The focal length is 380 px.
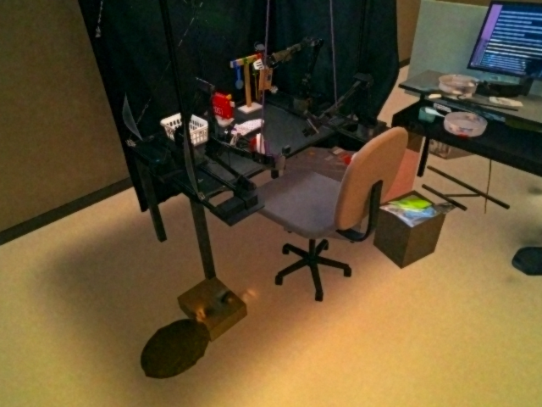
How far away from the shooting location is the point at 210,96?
195.2 centimetres

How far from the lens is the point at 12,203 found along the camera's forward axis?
270.1 cm

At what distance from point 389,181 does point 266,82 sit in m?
1.214

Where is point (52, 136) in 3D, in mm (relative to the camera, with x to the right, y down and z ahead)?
(-1536, -469, 2696)

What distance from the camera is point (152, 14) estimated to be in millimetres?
2065

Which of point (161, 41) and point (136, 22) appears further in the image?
point (161, 41)

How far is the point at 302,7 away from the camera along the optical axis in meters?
2.388

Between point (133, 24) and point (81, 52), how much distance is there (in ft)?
2.630

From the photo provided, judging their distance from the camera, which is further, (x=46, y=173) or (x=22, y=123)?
(x=46, y=173)

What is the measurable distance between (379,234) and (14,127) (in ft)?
8.231

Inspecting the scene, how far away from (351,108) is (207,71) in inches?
37.71

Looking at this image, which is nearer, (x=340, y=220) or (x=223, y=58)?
(x=340, y=220)

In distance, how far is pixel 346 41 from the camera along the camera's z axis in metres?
2.250

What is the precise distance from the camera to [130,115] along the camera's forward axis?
1.920 metres

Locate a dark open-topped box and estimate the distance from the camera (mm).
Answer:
(387,231), 2451 mm

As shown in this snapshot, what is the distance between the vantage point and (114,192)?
3208mm

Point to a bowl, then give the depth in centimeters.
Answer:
(468, 85), 230.5 centimeters

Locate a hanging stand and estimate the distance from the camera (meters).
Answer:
(249,106), 2.669 meters

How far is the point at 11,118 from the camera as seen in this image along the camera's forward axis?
2.476 metres

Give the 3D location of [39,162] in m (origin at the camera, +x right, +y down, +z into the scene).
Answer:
(-1.638, -0.291, 2.707)
